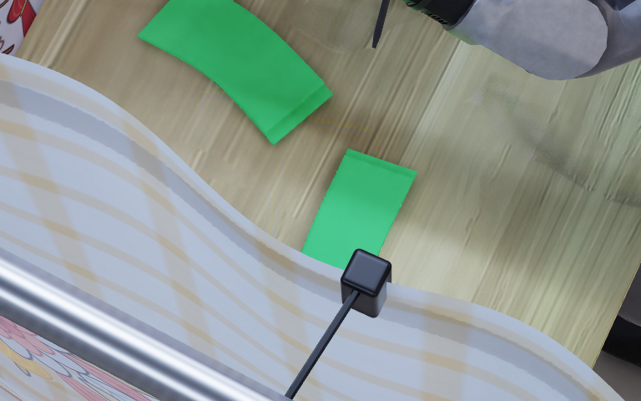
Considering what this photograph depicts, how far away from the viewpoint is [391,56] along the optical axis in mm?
1657

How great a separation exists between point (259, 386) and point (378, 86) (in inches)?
37.44

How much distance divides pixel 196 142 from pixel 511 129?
0.231m

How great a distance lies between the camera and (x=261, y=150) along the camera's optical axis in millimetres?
1635

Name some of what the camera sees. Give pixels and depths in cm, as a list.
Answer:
- green strip [290,88]: 164.6 cm

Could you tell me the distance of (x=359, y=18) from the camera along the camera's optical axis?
1667mm

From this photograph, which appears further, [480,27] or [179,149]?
[179,149]

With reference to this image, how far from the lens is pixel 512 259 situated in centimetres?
160.2

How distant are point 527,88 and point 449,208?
0.110 metres

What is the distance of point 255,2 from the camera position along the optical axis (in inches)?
65.90

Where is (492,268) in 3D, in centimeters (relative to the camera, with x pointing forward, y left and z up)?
(160.1, -12.4, -4.9)

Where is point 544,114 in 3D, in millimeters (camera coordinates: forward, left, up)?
(1638, -164, 63)

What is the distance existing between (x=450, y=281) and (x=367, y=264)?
853 mm

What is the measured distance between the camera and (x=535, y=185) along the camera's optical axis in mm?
1620

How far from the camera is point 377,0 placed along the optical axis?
167.2 centimetres

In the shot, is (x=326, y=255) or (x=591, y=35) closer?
(x=591, y=35)

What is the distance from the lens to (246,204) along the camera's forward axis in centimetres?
162.2
